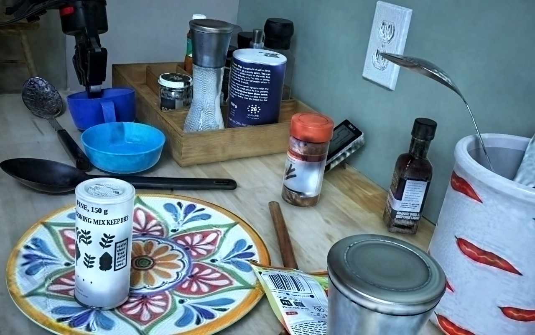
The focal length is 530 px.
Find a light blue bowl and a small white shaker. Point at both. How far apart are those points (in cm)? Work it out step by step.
Light blue bowl: pixel (131, 142), depth ~ 81.7 cm
Small white shaker: pixel (104, 243), depth ~ 46.0 cm
Difference across the image ~ 12.4 cm
Depth difference = 81.7 - 46.0 = 35.7 cm
Total distance = sqrt(difference across the image**2 + depth difference**2) = sqrt(12.4**2 + 35.7**2) = 37.8 cm
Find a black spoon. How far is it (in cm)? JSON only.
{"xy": [54, 181], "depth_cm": 70.0}
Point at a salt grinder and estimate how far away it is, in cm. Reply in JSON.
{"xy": [204, 101], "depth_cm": 80.1}
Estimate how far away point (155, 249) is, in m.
0.59
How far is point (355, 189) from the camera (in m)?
0.79
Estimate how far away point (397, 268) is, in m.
0.29
